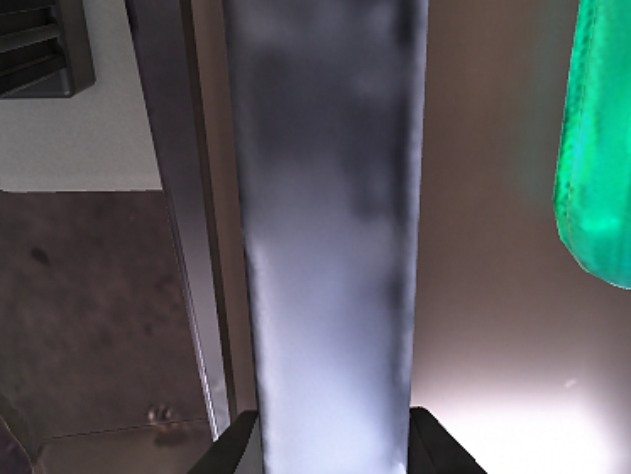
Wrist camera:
1. How far does the surface at (210, 24) lie from the point of view of this shot?
9.2 centimeters.
2. Identify whichever of the surface at (626, 193) and the surface at (486, 188) lies farther from the camera.
The surface at (486, 188).
3. Which one's further back, the surface at (614, 154) or the surface at (526, 285)?
The surface at (526, 285).
4. How far away does the surface at (381, 129) sit from the point where this was shot?
8.7 centimeters.
5. How far away from the viewer does the surface at (362, 215) sit?
9.3 centimeters.
